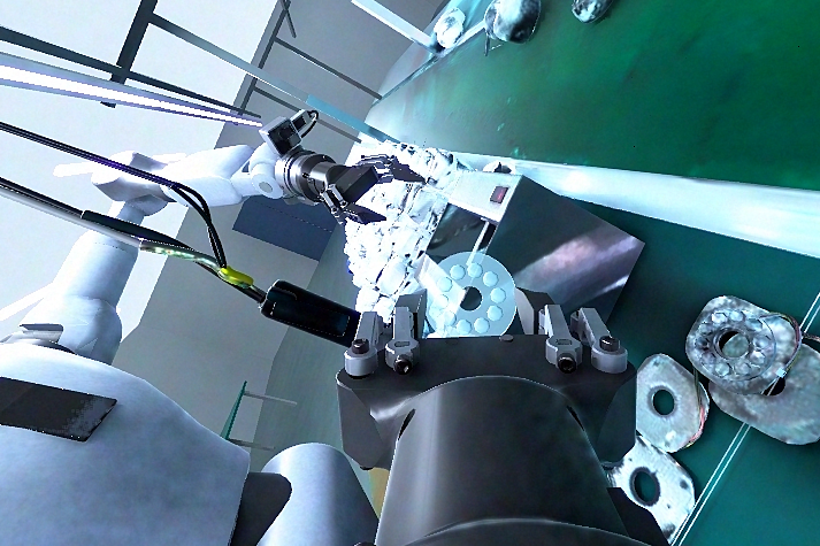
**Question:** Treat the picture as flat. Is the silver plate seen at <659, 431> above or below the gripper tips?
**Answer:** below

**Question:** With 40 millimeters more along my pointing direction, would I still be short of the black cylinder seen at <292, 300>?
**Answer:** yes

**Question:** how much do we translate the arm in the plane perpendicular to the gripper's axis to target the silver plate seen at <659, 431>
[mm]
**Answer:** right by 135 millimeters; down by 107 millimeters

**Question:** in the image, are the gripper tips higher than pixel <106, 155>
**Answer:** no

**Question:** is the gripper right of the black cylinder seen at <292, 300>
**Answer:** yes

